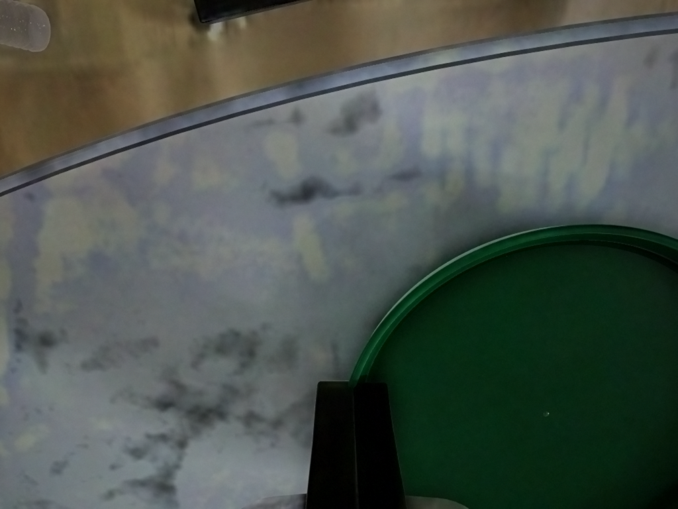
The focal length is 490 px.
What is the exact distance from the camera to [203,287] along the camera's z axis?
10.7 cm

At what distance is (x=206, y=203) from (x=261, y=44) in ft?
2.390

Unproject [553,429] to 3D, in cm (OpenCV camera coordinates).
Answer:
(4.7, 3.8, 10.5)

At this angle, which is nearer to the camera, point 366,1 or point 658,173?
point 658,173

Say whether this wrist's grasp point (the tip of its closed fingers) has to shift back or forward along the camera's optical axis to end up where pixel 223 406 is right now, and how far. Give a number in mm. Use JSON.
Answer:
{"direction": "forward", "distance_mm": 17}

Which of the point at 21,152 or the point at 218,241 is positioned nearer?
the point at 218,241

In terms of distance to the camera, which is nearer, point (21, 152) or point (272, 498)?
point (272, 498)

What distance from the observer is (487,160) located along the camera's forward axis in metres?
0.097

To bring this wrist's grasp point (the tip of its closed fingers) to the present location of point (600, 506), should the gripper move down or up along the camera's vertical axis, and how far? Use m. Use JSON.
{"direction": "down", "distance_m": 0.024}

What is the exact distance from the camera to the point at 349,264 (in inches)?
4.15

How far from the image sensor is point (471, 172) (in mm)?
98

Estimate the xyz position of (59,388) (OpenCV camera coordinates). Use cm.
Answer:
(-6.7, 3.2, 11.7)

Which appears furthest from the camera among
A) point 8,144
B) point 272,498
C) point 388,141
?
point 8,144

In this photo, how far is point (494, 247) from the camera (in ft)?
0.278

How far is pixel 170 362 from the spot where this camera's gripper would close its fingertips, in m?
0.045

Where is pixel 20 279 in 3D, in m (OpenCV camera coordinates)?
(-0.070, 0.005, 0.107)

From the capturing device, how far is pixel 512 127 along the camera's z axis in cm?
9.5

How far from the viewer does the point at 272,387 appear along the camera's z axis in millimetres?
117

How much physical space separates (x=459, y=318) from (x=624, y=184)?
0.044 metres

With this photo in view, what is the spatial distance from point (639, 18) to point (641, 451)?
90mm

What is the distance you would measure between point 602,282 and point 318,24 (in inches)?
29.30

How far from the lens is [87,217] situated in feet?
0.334

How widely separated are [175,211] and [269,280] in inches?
0.97

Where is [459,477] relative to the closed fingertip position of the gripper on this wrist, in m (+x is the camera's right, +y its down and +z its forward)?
(0.025, 0.016, 0.008)

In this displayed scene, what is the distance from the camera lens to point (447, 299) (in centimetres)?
9.4

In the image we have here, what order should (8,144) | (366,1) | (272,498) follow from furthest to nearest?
(8,144)
(366,1)
(272,498)

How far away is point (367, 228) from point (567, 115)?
44mm
